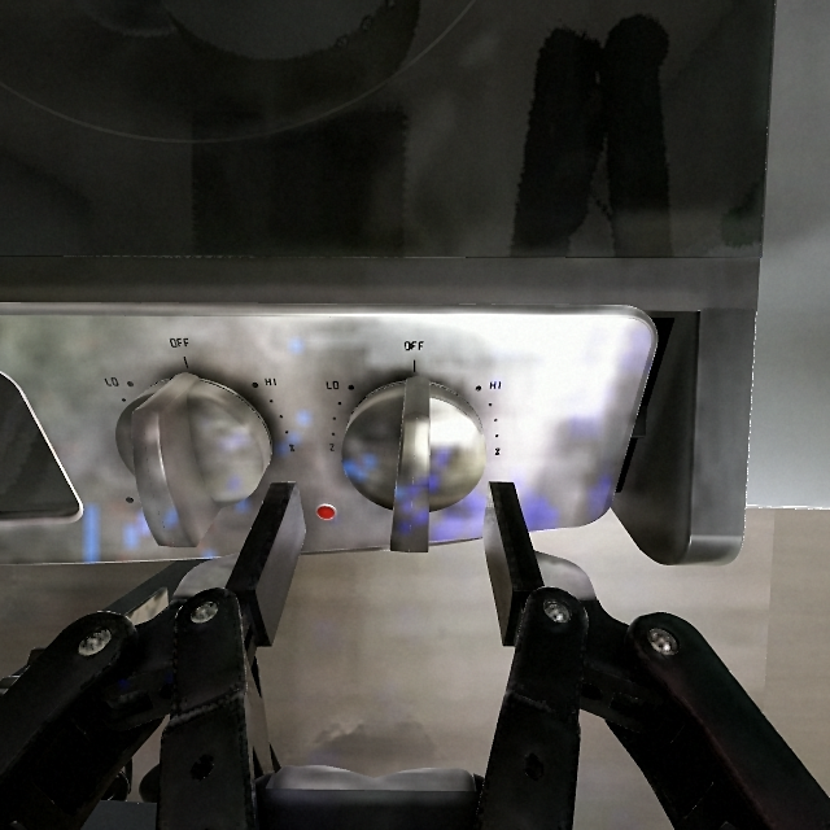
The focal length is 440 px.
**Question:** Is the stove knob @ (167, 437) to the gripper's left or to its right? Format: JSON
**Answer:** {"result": "left"}

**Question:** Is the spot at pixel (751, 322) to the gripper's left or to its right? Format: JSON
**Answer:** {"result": "right"}

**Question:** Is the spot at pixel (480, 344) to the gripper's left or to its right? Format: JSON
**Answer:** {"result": "right"}

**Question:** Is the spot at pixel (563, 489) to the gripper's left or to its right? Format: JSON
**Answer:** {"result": "right"}

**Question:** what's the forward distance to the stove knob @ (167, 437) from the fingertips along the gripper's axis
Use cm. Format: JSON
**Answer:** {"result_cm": 0.6}

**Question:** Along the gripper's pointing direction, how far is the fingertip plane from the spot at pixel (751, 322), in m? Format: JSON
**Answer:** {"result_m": 0.034}

